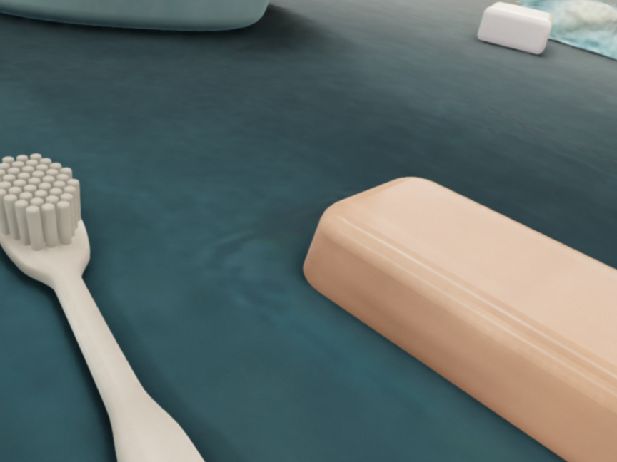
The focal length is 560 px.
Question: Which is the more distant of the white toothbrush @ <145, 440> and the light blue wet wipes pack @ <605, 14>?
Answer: The light blue wet wipes pack is farther.

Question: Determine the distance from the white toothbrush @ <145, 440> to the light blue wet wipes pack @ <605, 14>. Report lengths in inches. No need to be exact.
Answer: ~21 in

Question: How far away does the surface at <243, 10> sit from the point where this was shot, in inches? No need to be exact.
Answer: The camera is 12 in from the surface at <243, 10>.

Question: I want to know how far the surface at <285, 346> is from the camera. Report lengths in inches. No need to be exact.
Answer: The surface at <285, 346> sits about 4 in away.

